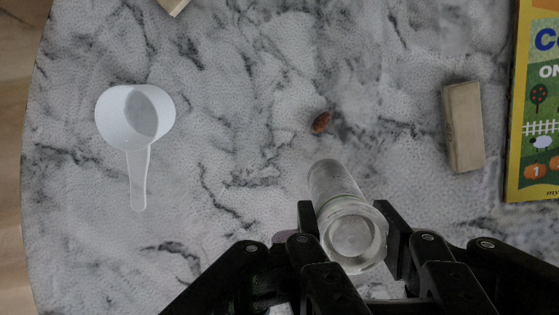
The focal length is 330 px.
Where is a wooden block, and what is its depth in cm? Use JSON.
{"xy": [463, 156], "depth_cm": 28.5}
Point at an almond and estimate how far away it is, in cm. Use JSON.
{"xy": [322, 122], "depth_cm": 28.2}
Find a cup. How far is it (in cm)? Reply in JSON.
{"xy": [137, 133], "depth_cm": 28.6}
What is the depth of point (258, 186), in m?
0.305
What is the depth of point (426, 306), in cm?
9.0
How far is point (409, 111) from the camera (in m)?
0.290
